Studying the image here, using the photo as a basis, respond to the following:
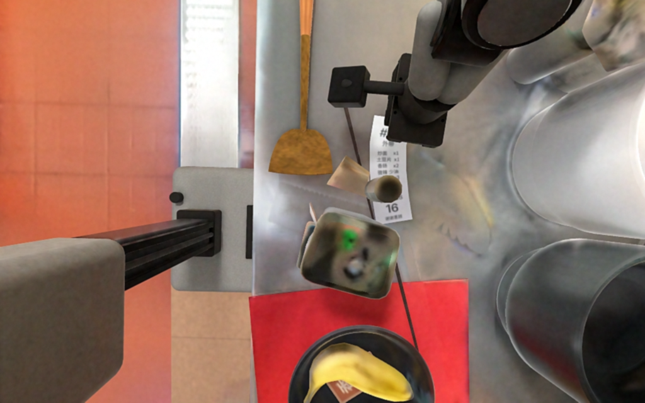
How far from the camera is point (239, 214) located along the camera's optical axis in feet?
3.441

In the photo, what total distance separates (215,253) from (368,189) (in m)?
0.837

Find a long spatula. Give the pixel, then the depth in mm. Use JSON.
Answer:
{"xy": [302, 150], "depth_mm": 411}

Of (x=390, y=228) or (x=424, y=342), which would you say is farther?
(x=424, y=342)

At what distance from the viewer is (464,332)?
1.463 ft

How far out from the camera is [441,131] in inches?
13.19

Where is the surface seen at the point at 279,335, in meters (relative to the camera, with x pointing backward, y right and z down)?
(-0.439, -0.067, 0.208)

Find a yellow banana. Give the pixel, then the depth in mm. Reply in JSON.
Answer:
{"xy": [354, 369], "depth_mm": 407}

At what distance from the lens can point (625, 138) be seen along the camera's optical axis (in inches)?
10.79

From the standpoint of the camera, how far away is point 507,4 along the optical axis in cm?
16.3

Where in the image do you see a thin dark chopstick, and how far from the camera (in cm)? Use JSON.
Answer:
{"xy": [401, 286], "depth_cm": 43.9}

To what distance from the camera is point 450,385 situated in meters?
0.447

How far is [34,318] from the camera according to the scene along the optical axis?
0.231m

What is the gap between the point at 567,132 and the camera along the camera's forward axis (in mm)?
339

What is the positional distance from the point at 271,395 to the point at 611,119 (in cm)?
55.8

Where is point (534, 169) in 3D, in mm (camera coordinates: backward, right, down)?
(-387, 289, -43)

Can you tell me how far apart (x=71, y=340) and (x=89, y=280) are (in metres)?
0.055

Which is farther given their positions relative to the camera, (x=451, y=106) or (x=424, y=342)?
(x=424, y=342)

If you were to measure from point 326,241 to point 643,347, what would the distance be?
42.8cm

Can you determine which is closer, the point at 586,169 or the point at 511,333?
the point at 586,169
